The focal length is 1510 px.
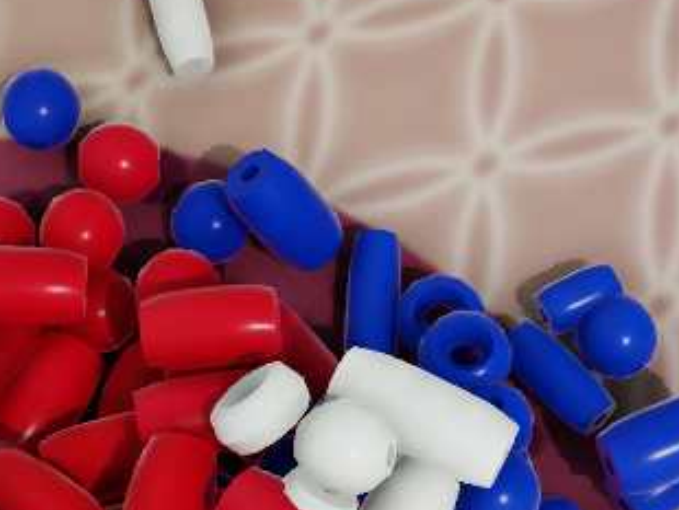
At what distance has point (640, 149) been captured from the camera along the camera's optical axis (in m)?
0.312

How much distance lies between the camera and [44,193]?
31.7 cm

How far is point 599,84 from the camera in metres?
0.318

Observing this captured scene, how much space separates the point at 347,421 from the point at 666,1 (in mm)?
134

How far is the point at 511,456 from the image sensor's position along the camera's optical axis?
0.259m

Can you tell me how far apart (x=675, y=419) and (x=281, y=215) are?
8.2 centimetres

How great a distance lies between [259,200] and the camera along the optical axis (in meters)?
0.284

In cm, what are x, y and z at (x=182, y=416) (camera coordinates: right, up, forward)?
(-2.7, -2.8, 25.8)

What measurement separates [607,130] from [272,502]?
0.119 m

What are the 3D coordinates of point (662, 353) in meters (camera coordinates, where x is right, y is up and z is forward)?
(0.064, -0.019, 0.296)

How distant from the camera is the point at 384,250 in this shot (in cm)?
29.6

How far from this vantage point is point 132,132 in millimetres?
304

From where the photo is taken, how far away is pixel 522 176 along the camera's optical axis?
0.312 m
